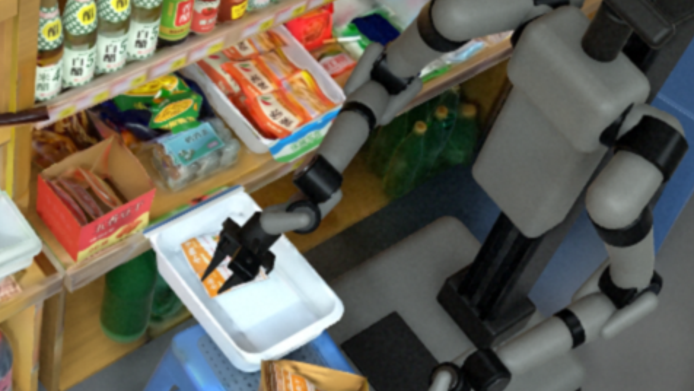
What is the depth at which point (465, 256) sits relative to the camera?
297.2cm

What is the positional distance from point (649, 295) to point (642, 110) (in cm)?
33.3

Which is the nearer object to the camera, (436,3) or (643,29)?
(643,29)

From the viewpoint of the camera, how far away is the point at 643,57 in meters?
2.11

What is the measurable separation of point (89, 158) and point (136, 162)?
0.09m

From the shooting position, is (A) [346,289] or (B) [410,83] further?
(A) [346,289]

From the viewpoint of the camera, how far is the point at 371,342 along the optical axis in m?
2.80

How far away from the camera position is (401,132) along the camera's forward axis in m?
3.13

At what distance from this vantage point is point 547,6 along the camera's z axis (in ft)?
6.97

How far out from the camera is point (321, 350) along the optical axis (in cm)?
247.8

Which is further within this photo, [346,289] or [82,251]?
[346,289]

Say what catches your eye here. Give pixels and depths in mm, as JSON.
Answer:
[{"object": "white plastic tray", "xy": [273, 327], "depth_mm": 2469}, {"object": "clear egg pack", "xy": [190, 155], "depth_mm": 2550}, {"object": "dark pan handle", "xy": [37, 115], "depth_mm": 2154}]

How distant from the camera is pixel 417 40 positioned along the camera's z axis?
2.20 metres

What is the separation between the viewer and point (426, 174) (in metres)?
3.25

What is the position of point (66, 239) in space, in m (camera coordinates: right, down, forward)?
(-0.488, 0.077, 2.418)

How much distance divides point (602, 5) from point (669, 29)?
11.6 centimetres

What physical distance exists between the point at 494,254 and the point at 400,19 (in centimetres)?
56.4

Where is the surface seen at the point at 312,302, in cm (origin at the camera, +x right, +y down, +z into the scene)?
(-6.2, 19.3, 250.4)
